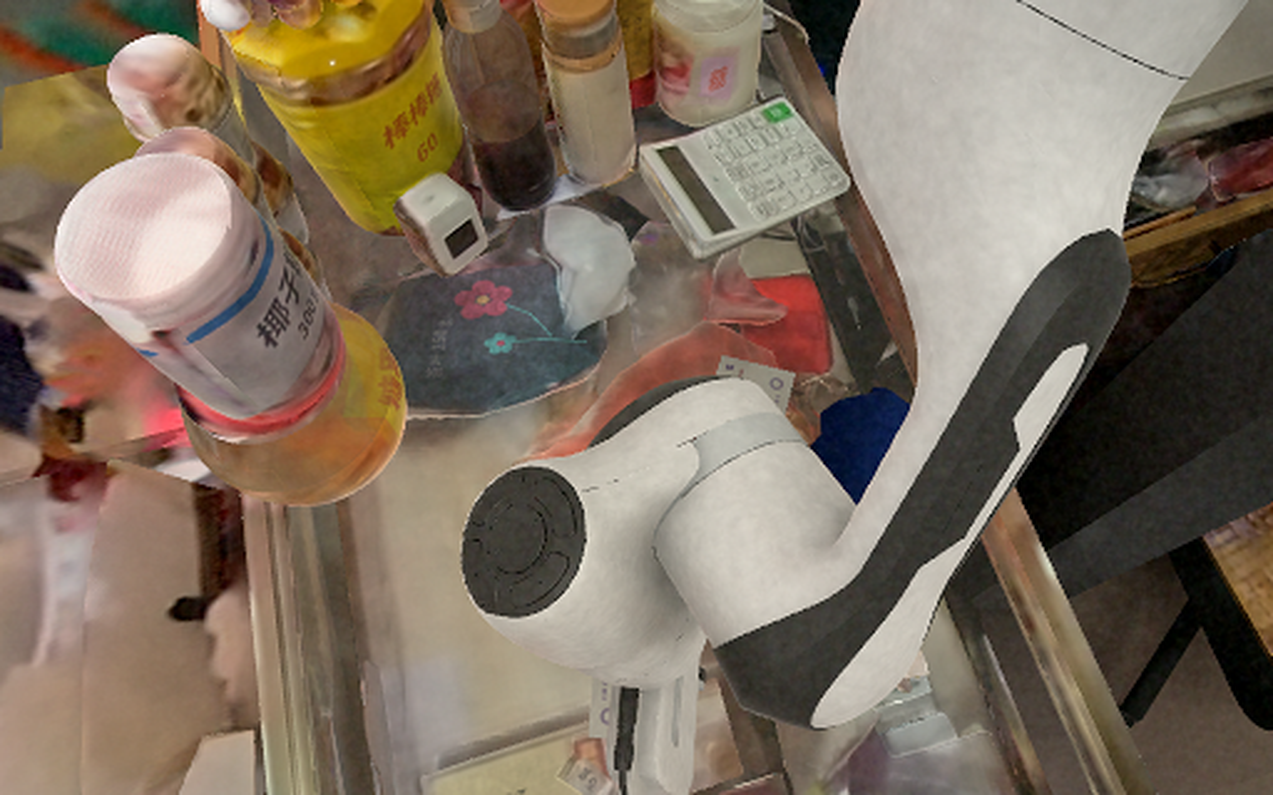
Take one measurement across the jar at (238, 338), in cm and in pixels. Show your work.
True size ≈ 9.7 cm
Edge pixels: (180, 384), (313, 281)
Size in pixels = sqrt((313 - 180)^2 + (384 - 281)^2) = 168 px
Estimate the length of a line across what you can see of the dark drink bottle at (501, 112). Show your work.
True size ≈ 6.3 cm
Edge pixels: (462, 121), (539, 104)
Size in pixels = sqrt((539 - 462)^2 + (121 - 104)^2) = 79 px
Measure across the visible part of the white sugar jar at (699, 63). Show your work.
True size ≈ 9.3 cm
Edge pixels: (654, 63), (758, 63)
Size in pixels = 758 - 654 = 104 px
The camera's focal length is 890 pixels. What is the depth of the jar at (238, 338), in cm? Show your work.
Distance = focal length * true size / size in pixels = 890 * 9.7 / 168 = 51.4 cm
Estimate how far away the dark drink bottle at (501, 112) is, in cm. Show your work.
Distance = focal length * true size / size in pixels = 890 * 6.3 / 79 = 71.0 cm
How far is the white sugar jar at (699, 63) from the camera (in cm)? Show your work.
Distance = focal length * true size / size in pixels = 890 * 9.3 / 104 = 79.6 cm
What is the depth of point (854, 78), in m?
0.314
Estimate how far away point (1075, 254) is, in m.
0.288
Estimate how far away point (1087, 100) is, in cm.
27.4
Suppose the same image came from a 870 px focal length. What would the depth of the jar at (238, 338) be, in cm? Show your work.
Distance = focal length * true size / size in pixels = 870 * 9.7 / 168 = 50.2 cm
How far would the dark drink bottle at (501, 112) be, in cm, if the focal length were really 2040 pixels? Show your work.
Distance = focal length * true size / size in pixels = 2040 * 6.3 / 79 = 162.7 cm
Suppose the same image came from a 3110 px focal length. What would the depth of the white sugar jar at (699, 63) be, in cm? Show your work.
Distance = focal length * true size / size in pixels = 3110 * 9.3 / 104 = 278.1 cm
